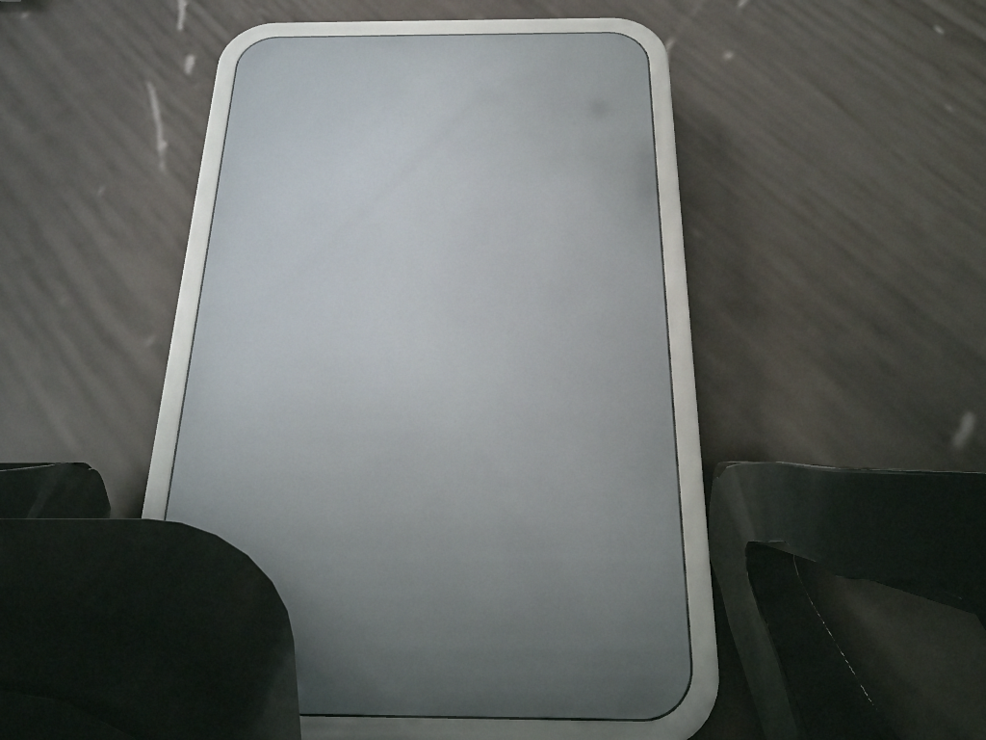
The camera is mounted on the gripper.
By how much should the gripper move forward to bring its tips level with pixel 973,12? 5.9 cm
Check whether pixel 953,212 lies right of the TCP. Yes
Say whether I should move up or down, in my camera's view, to point at pixel 953,212. Up
What distance lies between pixel 578,51 and the tips of the gripper? 7.4 cm
